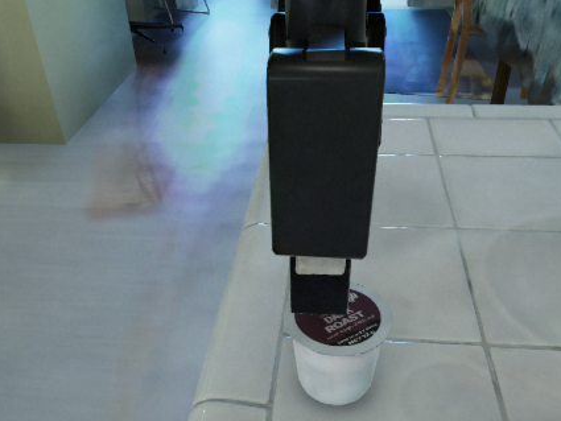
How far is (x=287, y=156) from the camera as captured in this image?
140 millimetres

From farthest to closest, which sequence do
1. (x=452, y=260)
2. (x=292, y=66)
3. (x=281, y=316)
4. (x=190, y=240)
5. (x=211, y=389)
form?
(x=190, y=240) > (x=452, y=260) > (x=281, y=316) > (x=211, y=389) > (x=292, y=66)

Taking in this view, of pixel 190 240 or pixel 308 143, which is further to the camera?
pixel 190 240

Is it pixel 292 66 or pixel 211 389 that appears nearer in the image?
pixel 292 66

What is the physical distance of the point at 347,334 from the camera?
0.814 ft

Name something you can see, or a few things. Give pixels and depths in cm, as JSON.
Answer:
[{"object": "small cup", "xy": [342, 372], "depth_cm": 25.1}]

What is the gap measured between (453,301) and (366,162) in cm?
21.9

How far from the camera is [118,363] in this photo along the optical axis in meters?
1.493

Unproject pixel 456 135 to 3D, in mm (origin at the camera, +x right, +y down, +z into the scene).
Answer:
(159, -68, 519)

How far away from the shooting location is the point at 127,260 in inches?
74.10

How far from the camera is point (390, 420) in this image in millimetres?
262

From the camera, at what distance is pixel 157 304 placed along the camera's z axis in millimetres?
1692

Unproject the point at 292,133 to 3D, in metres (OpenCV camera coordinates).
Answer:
(0.003, -0.018, 0.136)

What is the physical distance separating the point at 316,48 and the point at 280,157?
27mm

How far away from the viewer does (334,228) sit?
15.2cm

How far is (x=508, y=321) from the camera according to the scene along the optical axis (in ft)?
1.038

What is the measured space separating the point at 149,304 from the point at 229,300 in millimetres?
1424

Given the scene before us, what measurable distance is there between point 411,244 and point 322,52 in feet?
0.875
